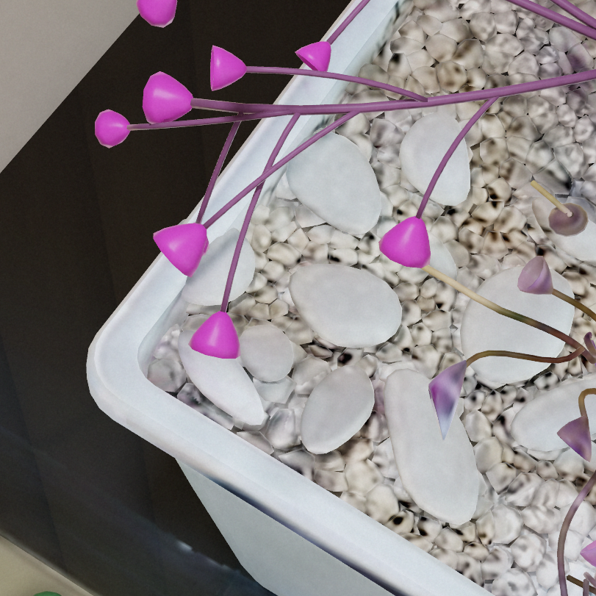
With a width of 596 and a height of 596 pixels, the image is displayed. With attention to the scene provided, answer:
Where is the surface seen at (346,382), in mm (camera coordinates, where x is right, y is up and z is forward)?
(11, -20, 511)

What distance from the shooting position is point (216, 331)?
0.36 meters

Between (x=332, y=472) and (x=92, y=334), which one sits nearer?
(x=332, y=472)

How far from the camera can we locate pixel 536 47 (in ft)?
1.85

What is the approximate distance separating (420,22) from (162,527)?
0.17m

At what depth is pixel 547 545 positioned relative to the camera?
1.644 ft

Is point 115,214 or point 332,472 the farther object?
point 115,214

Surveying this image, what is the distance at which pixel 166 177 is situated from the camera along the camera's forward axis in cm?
68.4

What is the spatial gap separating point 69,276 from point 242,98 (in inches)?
3.27

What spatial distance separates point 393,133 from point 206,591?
0.15 metres

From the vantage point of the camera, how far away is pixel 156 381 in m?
0.52

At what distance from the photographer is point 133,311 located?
0.52 metres

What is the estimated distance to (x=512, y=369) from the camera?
0.52 m

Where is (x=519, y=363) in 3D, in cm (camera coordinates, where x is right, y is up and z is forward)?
(5.2, -1.5, 51.5)

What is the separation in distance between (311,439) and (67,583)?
0.15 meters

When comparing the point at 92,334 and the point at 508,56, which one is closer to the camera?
the point at 508,56

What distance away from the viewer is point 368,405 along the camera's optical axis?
50.8cm
